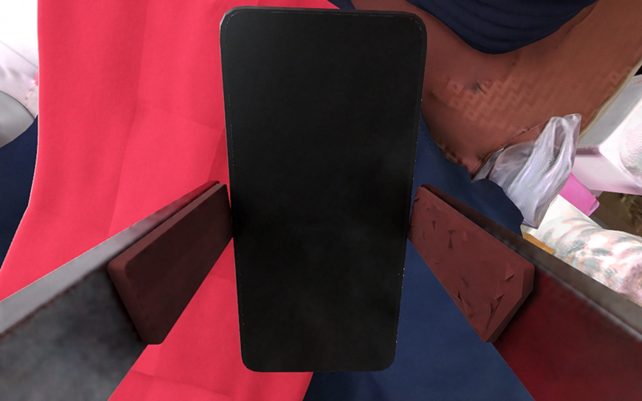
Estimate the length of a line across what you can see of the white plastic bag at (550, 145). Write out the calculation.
Physical span ≈ 13.4 cm
Edge pixels: (509, 199), (576, 113)
Span in pixels = √((576 − 509)² + (199 − 113)²) = 109 px
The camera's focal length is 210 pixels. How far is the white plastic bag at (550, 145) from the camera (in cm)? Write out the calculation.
Distance from the camera = focal length × physical span ÷ span in pixels = 210 × 13.4 ÷ 109 = 25.8 cm
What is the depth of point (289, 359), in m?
0.09
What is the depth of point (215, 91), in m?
0.14
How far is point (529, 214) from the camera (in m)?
0.24
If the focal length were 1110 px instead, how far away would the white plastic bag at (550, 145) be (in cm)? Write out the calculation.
Distance from the camera = focal length × physical span ÷ span in pixels = 1110 × 13.4 ÷ 109 = 136.5 cm
